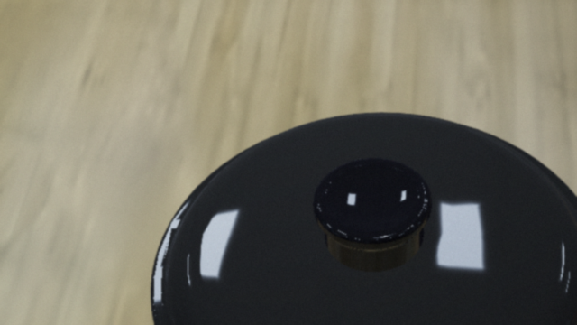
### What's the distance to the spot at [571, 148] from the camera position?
Approximately 0.358 m

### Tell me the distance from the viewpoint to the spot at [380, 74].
Approximately 0.390 m

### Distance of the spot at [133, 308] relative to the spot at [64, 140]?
Approximately 0.075 m

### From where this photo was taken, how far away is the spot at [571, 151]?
Approximately 0.357 m

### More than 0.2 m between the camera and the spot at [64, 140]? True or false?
True

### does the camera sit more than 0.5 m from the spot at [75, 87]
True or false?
False

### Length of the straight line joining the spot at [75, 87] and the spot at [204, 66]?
Approximately 0.043 m

